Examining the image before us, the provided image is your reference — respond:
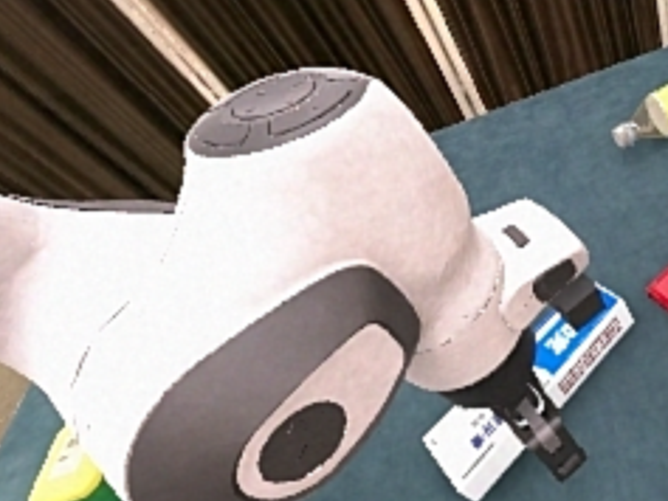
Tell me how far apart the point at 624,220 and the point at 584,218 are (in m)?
0.051

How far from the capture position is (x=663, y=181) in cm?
55.5

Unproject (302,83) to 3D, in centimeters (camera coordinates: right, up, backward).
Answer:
(-0.6, 6.7, -22.8)

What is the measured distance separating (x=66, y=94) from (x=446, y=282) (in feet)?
4.251

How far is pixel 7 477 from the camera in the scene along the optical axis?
0.886 metres

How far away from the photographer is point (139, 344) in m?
0.221

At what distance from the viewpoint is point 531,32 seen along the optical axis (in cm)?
116.1

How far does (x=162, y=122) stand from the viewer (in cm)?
148.7

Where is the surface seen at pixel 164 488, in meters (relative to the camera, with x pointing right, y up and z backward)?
(-0.043, -0.074, -0.210)

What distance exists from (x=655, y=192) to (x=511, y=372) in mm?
391

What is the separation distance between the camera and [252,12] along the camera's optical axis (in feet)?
4.216

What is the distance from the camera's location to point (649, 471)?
0.401 m

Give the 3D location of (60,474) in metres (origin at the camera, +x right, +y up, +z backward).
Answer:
(-0.234, -0.221, -0.719)

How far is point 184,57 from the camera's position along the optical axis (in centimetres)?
144.5

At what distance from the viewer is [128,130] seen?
1460mm
